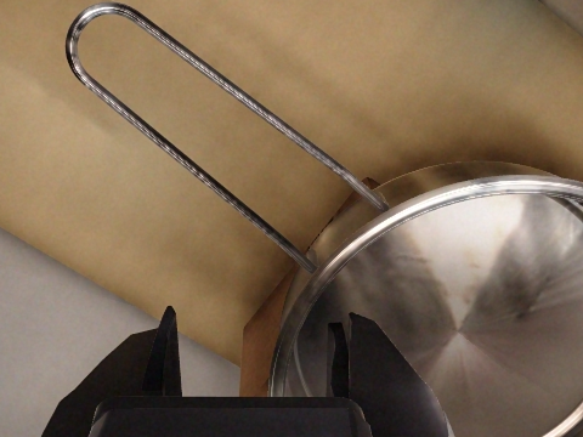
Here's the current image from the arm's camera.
distance between point (320, 138) and point (219, 90) (m): 0.033
sensor-to-point (219, 90) distance (m): 0.182
point (423, 306) → point (392, 186) length (m): 0.037
point (320, 138) or point (423, 306) farther away: point (320, 138)
point (296, 355) depth from viewpoint (m): 0.166
point (154, 364) distance from viewpoint (m): 0.110
camera-to-point (392, 186) distance (m): 0.144
